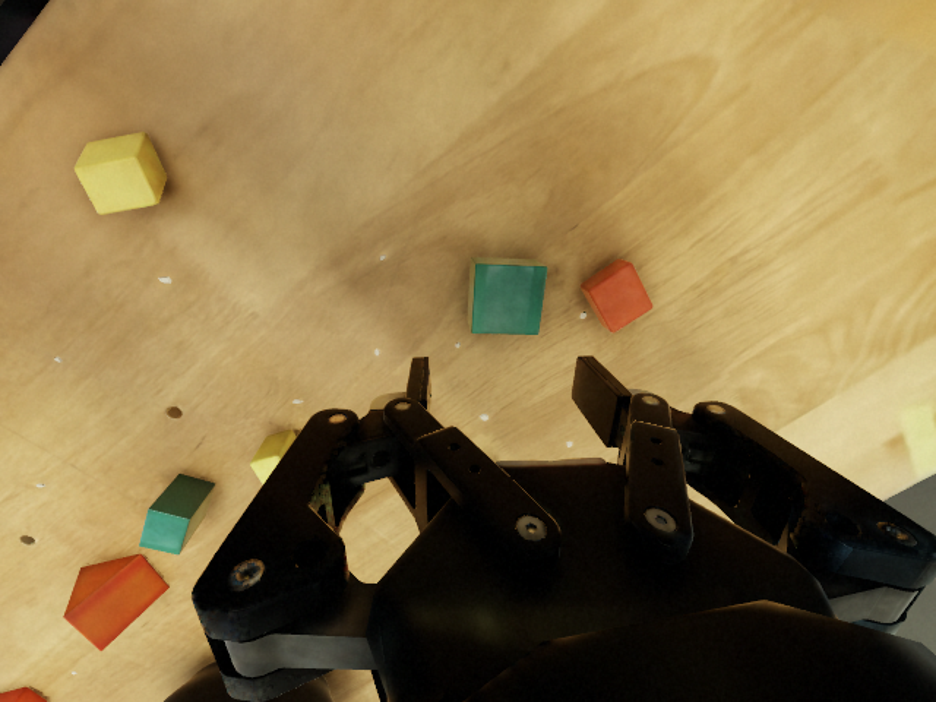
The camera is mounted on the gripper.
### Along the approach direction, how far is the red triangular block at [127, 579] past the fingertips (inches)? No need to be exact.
2

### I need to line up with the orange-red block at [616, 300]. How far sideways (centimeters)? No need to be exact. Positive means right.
8

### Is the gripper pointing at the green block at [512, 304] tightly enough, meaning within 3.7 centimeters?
yes

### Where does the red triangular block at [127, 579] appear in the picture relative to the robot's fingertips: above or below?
below

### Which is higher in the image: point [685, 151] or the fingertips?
point [685, 151]

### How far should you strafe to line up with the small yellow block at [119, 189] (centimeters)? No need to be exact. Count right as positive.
-17

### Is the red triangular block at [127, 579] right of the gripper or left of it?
left

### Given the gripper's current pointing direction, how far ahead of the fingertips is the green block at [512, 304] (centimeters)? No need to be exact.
4

